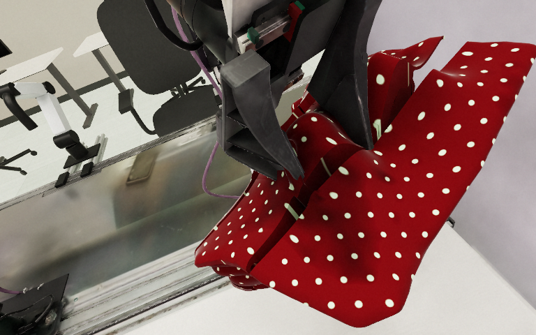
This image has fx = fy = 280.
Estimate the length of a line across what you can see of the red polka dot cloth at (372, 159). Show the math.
Actual size: about 16.7 cm
Edges: (291, 114), (455, 206)
Size in pixels = sqrt((455 - 291)^2 + (206 - 114)^2) = 188 px
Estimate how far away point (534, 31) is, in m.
0.292
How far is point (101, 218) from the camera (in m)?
0.753
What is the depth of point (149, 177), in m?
0.828
